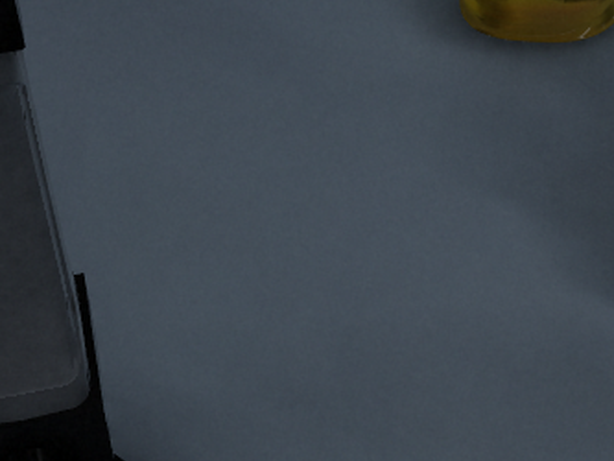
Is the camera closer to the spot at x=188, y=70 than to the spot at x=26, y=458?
no
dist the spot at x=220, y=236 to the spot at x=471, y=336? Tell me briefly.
Somewhere around 15.2 centimetres.
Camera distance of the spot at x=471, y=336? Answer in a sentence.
I'd estimate 75.4 centimetres.
